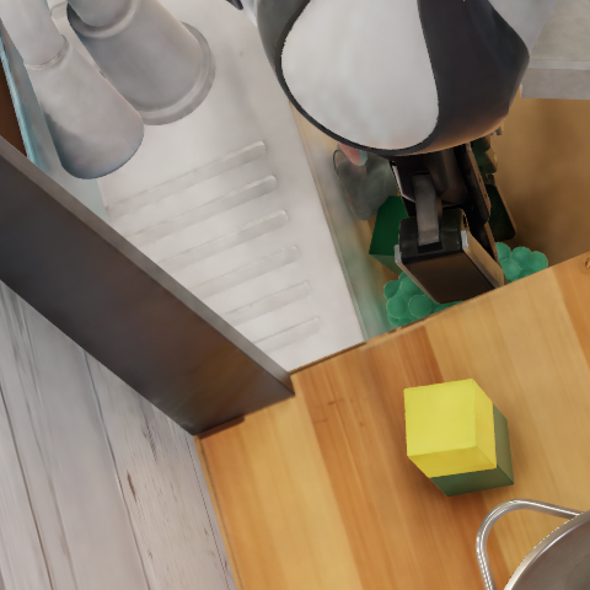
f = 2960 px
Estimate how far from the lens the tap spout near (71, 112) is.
1.16 m.
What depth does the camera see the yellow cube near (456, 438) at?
1.17 m.
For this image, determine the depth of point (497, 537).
1.22 m.
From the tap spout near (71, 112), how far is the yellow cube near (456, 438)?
0.20 m.
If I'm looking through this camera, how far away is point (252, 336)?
1.29 m.
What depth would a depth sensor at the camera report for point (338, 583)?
1.23 m.
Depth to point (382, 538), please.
1.23 m.
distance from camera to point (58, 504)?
1.06 m.
